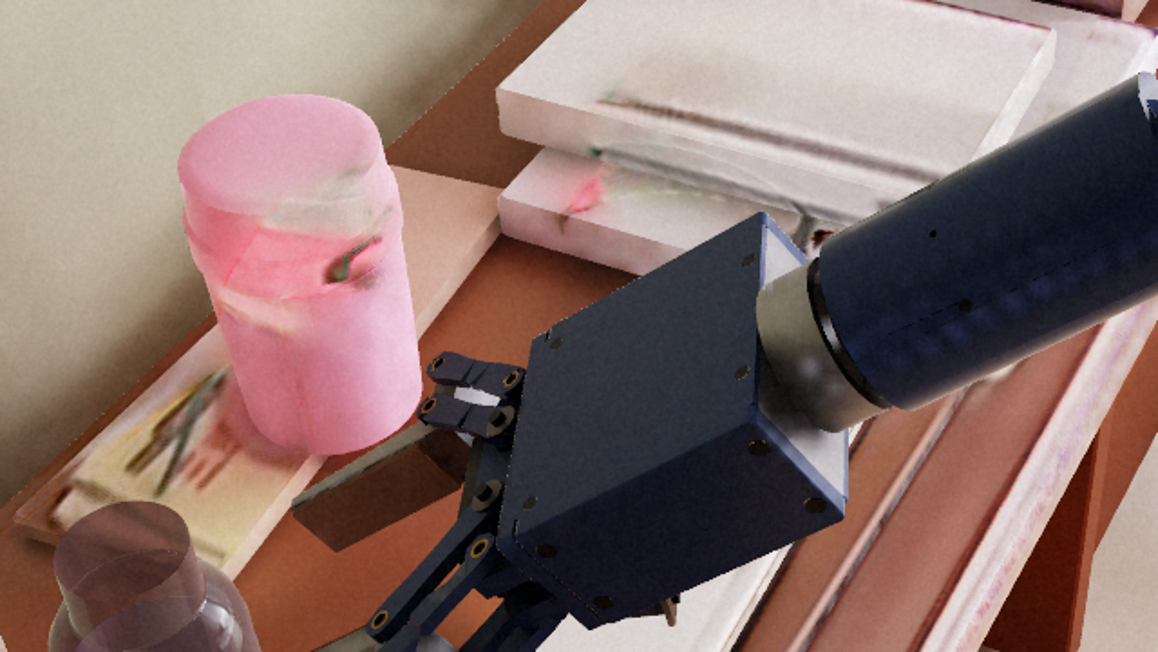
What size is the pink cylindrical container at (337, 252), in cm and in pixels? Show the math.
Real size: about 14.2 cm
Edges: (254, 99), (369, 445)
Apparent size = sqrt((369 - 254)^2 + (445 - 99)^2) = 365 px
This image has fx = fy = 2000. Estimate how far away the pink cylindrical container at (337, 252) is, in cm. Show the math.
Distance = focal length * real size / apparent size = 2000 * 14.2 / 365 = 77.8 cm
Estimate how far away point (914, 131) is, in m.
0.870
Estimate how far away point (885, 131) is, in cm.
87.1
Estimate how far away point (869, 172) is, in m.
0.848
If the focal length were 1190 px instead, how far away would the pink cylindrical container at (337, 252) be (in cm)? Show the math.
Distance = focal length * real size / apparent size = 1190 * 14.2 / 365 = 46.3 cm
